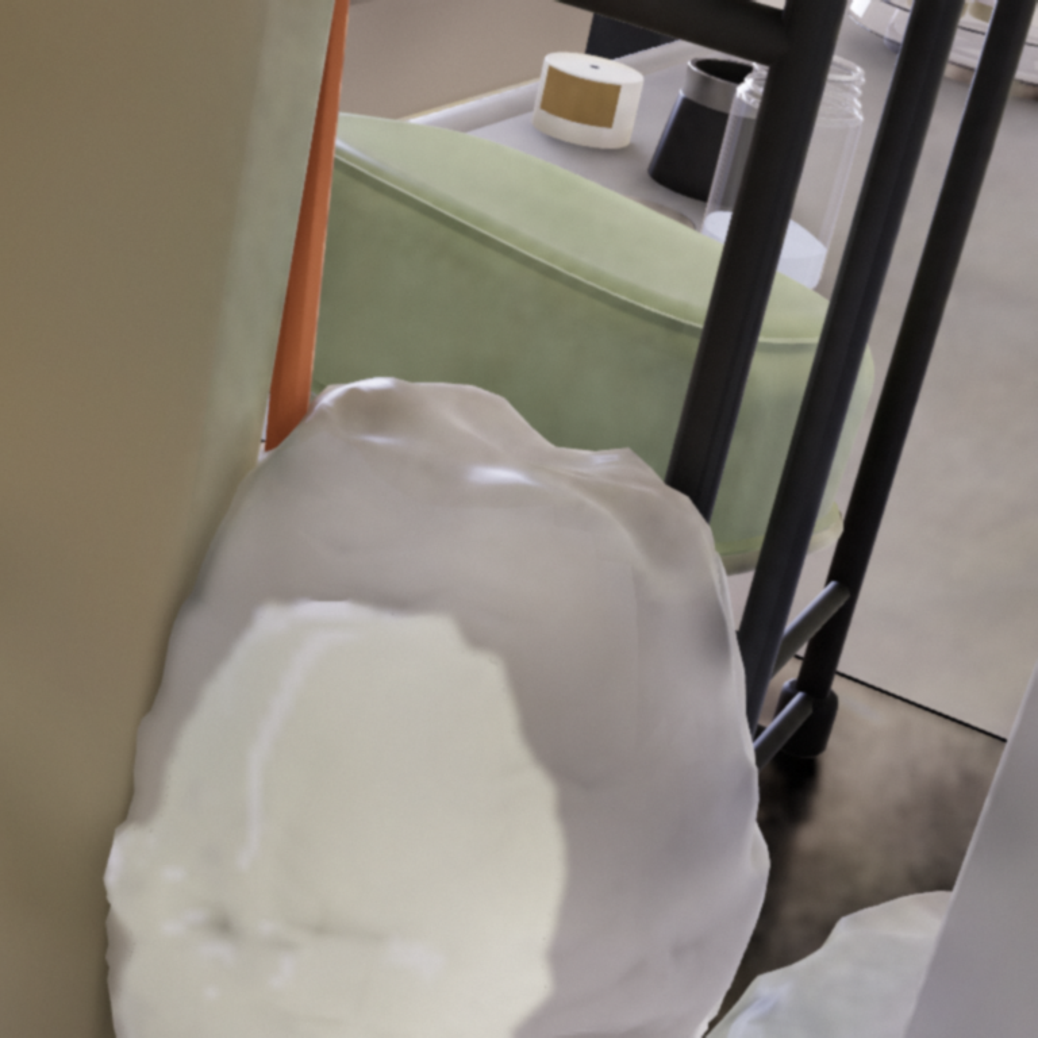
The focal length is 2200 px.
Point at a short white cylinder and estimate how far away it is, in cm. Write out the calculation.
Location: (595, 96)
Edges: (538, 89), (636, 111)
Size in the image = √((636 − 538)² + (111 − 89)²) = 100 px
Real size ≈ 4.7 cm
Distance = focal length × real size ÷ size in the image = 2200 × 4.7 ÷ 100 = 103.4 cm
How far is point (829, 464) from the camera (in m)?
0.41
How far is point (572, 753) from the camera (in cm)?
30.6
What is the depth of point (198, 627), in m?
0.33
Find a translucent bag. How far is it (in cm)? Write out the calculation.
Location: (592, 771)
Edges: (151, 707), (745, 707)
Size in the image = 745 − 151 = 594 px
Real size ≈ 9.0 cm
Distance = focal length × real size ÷ size in the image = 2200 × 9.0 ÷ 594 = 33.3 cm
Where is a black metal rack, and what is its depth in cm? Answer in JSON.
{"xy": [827, 621], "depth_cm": 53.0}
